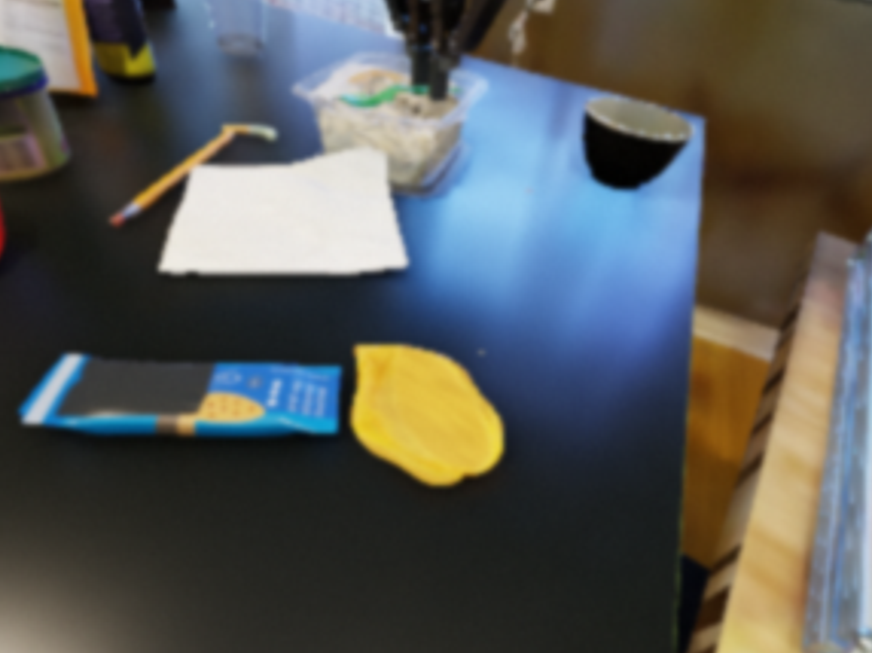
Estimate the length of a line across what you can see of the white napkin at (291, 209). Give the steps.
Actual size: about 16.6 cm
Endpoints: (180, 209), (393, 209)
Apparent size = 393 - 180 = 213 px
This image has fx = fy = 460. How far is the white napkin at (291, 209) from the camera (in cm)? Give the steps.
Depth = focal length * actual size / apparent size = 460 * 16.6 / 213 = 35.8 cm
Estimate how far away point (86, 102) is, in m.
0.478
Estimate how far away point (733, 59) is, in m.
1.143
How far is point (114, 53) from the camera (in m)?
0.494
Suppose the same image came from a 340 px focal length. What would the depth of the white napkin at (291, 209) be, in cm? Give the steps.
Depth = focal length * actual size / apparent size = 340 * 16.6 / 213 = 26.5 cm
